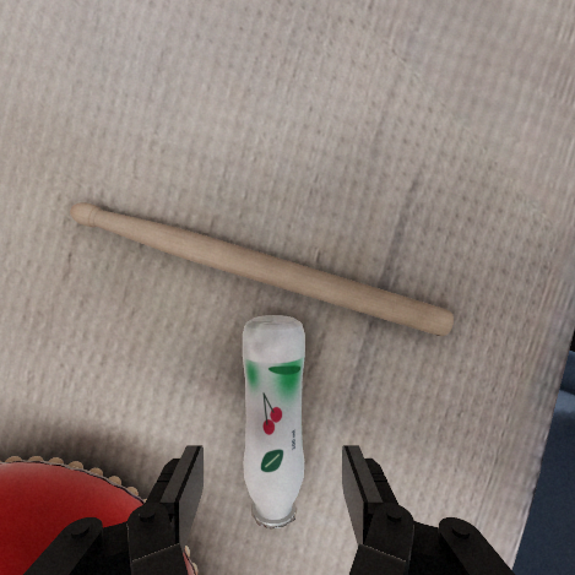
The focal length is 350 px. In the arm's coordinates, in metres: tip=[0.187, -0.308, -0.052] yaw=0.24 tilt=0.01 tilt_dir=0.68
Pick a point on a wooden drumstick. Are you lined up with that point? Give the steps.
Wooden drumstick: pixel (259, 265)
Going straight down, the gripper lands at: (273, 426)
Error right in the image ≈ -0.008 m
Error up in the image ≈ 0.086 m
Image right, in the arm's axes = (cos(yaw), sin(yaw)) = (cos(0.24), sin(0.24)) = (0.971, 0.238)
Image up, in the arm's axes = (-sin(yaw), cos(yaw)) = (-0.238, 0.971)
Move = error right × image right + error up × image up = -0.008 × (0.971, 0.238) + 0.086 × (-0.238, 0.971) = (-0.028, 0.082) m
Goal = tip + move = (0.187, -0.308) + (-0.028, 0.082) = (0.159, -0.226) m
Length of the move = √((-0.028)² + 0.082²) = 0.087 m
Lined up (within 0.02 m)? 0.087 ≥ 0.02, so no
